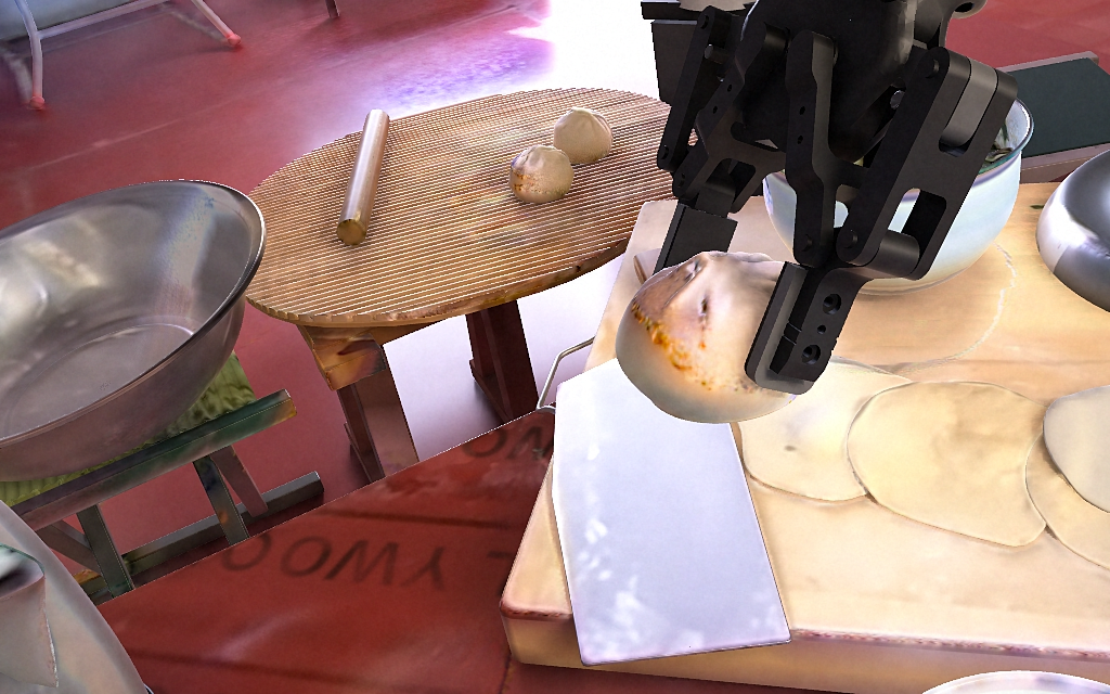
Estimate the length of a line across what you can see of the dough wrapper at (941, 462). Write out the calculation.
Real size ≈ 7.8 cm
Opposite edges: (849, 461), (1026, 464)
Apparent size = √((1026 − 849)² + (464 − 461)²) = 177 px
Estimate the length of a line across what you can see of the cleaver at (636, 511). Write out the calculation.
Real size ≈ 9.3 cm
Opposite edges: (557, 526), (749, 492)
Apparent size = √((749 − 557)² + (526 − 492)²) = 195 px
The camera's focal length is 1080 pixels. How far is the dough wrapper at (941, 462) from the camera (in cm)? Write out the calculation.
Distance from the camera = focal length × real size ÷ apparent size = 1080 × 7.8 ÷ 177 = 47.6 cm
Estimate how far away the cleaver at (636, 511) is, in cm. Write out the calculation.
Distance from the camera = focal length × real size ÷ apparent size = 1080 × 9.3 ÷ 195 = 51.5 cm
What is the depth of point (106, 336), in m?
1.016
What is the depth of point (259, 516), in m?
1.229
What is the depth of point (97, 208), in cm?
103.4
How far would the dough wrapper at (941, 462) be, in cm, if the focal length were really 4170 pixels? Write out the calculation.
Distance from the camera = focal length × real size ÷ apparent size = 4170 × 7.8 ÷ 177 = 183.8 cm
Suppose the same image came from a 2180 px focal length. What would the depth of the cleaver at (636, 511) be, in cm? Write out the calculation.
Distance from the camera = focal length × real size ÷ apparent size = 2180 × 9.3 ÷ 195 = 104.0 cm
